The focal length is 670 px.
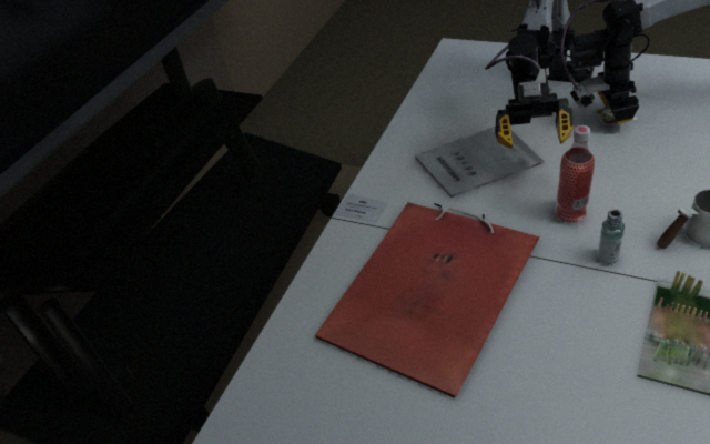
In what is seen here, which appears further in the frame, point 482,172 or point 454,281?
point 482,172

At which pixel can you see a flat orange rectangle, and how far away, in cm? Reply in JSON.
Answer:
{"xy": [421, 271], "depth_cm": 133.1}

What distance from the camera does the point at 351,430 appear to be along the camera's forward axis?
1.118m

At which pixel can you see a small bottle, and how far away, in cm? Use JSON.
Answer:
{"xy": [611, 254], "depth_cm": 127.5}

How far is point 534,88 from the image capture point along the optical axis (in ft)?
4.274

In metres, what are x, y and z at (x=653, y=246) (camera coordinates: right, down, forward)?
(0.585, 0.049, 1.312)

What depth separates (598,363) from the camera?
3.753 feet

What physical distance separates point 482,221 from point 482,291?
18.8 cm

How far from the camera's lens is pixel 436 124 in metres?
1.701

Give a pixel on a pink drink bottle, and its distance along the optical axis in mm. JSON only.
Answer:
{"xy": [582, 163], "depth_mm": 1284}

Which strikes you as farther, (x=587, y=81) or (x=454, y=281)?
(x=587, y=81)

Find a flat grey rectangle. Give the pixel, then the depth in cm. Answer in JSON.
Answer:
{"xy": [456, 168], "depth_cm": 155.2}

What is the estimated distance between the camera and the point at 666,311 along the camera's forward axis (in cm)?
119.1

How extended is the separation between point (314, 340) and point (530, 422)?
0.416 m

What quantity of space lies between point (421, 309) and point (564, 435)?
1.111 ft

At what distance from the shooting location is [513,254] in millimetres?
1325

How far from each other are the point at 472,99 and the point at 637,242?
618 mm

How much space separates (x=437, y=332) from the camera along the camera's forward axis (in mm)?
1222

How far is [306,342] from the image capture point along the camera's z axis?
126.2 cm

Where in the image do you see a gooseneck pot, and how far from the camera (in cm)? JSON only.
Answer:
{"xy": [688, 218], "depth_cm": 124.9}

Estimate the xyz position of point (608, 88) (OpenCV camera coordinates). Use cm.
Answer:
(57.7, -30.4, 152.5)

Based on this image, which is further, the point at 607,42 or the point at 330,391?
the point at 607,42
